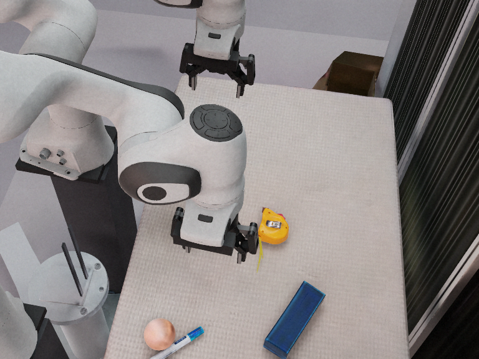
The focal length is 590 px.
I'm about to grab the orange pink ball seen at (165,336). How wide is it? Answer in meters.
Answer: 0.061
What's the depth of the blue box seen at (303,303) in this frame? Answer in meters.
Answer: 1.207
